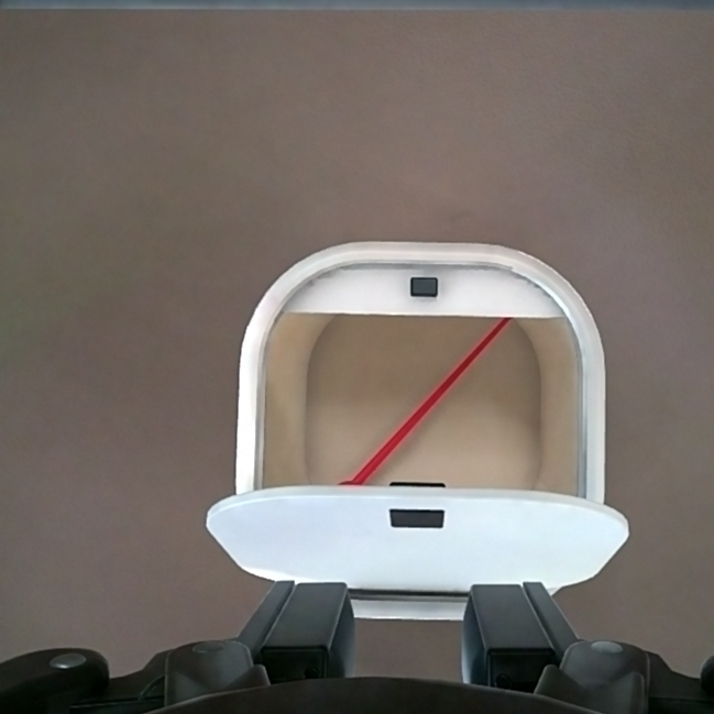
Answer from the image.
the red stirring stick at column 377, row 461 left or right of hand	Left
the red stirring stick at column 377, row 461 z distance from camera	41.1cm
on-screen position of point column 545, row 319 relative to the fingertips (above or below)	Above
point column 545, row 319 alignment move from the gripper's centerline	Right by 5.5cm; up by 7.8cm
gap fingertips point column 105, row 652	30.6cm
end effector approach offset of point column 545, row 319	18.8cm
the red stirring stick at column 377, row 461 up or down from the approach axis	Up
